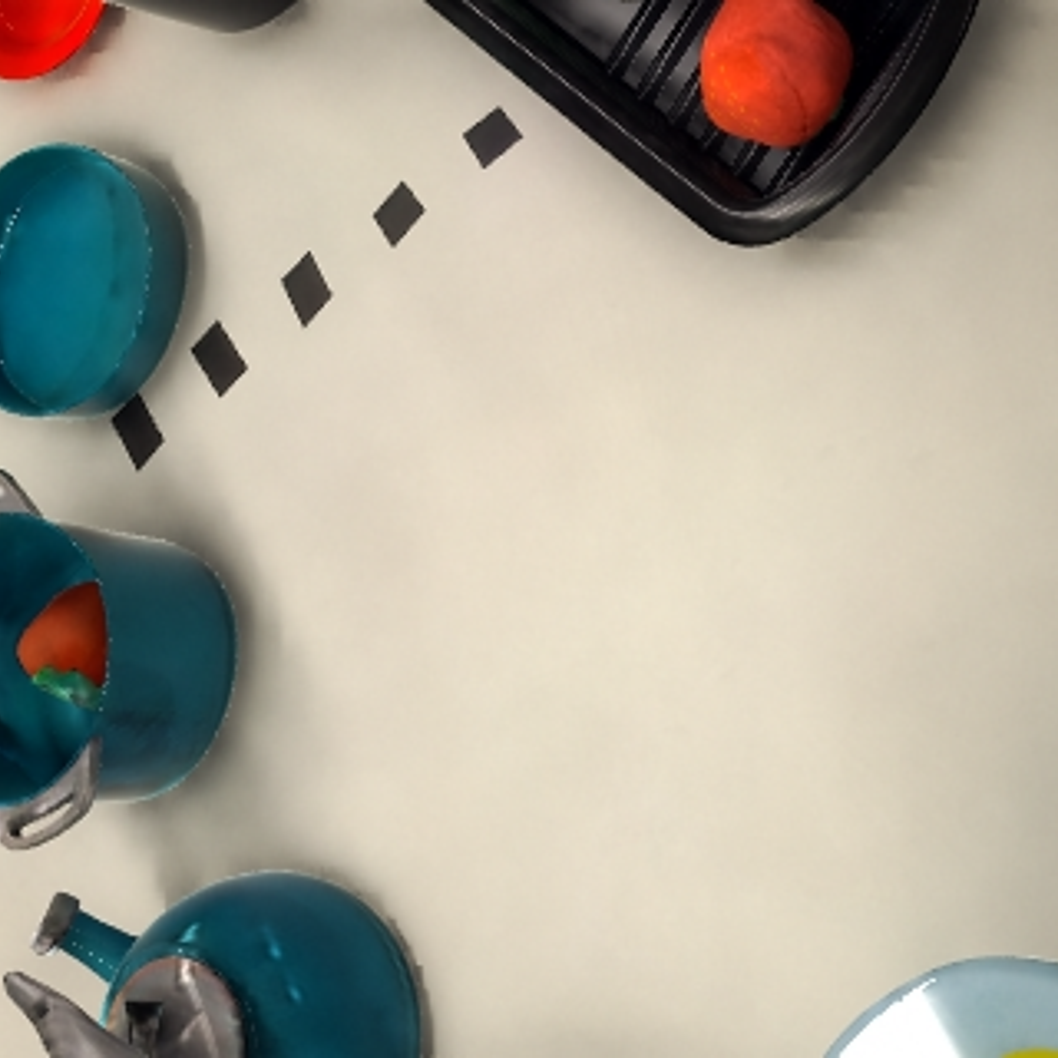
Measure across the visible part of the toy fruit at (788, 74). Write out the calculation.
Actual span ≈ 5.1 cm
Edges: (700, 74), (849, 74)
Span in pixels = 849 - 700 = 149 px
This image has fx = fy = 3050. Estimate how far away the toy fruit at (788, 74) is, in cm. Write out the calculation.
Depth = focal length × actual span / span in pixels = 3050 × 5.1 / 149 = 104.4 cm
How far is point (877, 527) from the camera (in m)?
1.055
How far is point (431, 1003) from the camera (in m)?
1.144
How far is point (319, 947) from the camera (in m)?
1.130
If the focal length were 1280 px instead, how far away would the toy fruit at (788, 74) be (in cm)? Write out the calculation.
Depth = focal length × actual span / span in pixels = 1280 × 5.1 / 149 = 43.8 cm
